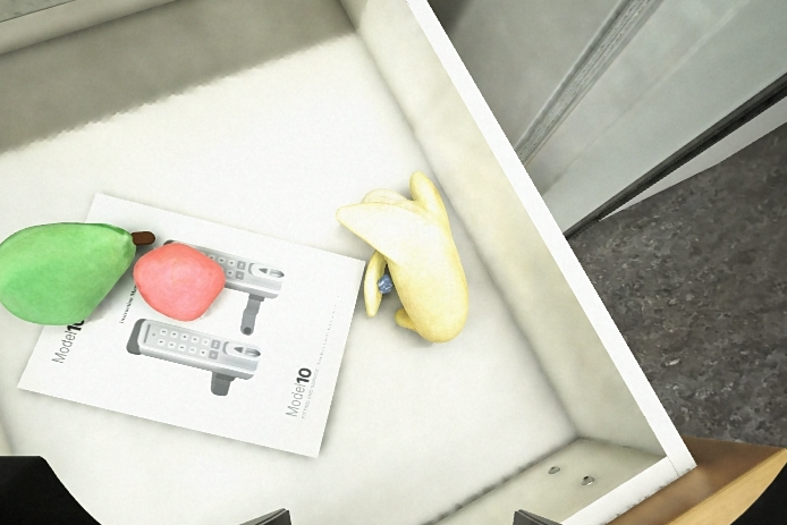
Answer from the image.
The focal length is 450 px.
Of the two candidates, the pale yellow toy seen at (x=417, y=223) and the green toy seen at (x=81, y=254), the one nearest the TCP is the pale yellow toy.
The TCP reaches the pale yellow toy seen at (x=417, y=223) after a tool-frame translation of 1.4cm right, 5.0cm up and 19.5cm forward.
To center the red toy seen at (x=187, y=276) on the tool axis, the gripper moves 13.5cm left and 2.4cm up.
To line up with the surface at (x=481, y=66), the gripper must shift right.
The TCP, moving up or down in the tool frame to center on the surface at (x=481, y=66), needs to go 15.7cm up.
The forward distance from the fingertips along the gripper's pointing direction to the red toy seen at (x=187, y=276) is 15.8cm.
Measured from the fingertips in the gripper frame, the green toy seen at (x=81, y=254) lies 20.3cm left, 3.7cm up and 16.0cm forward.
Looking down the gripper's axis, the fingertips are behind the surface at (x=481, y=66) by 40.8cm.
